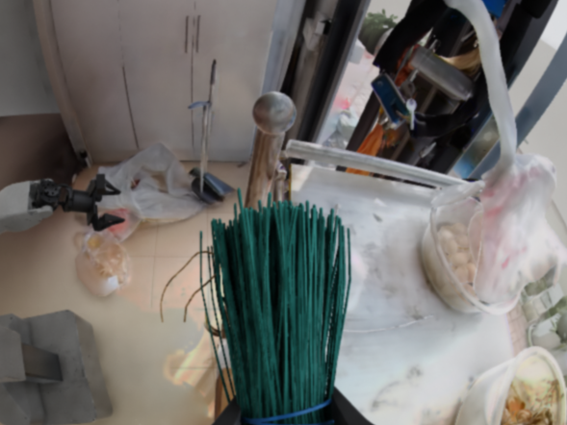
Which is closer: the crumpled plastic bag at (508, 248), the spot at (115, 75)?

the crumpled plastic bag at (508, 248)

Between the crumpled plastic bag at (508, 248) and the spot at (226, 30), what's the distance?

1407 mm

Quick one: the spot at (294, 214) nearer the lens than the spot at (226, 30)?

yes

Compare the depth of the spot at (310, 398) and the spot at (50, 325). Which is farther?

the spot at (50, 325)

